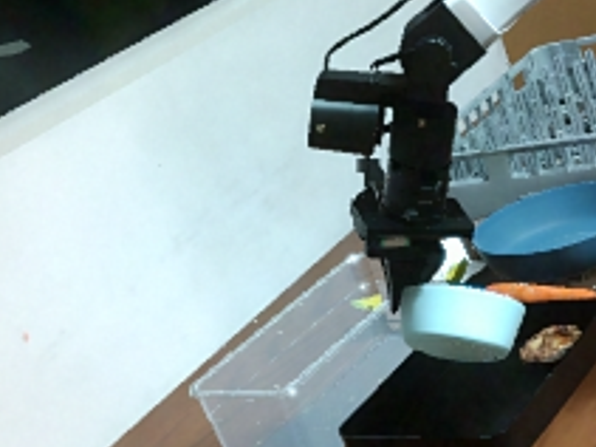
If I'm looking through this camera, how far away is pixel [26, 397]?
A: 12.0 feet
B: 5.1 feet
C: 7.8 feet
B: 5.1 feet

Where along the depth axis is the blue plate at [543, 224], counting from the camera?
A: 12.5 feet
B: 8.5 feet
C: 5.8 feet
C: 5.8 feet

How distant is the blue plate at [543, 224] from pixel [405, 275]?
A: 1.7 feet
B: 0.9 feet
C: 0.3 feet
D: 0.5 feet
A: 1.7 feet

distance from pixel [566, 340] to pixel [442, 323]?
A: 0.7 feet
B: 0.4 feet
A: 0.7 feet

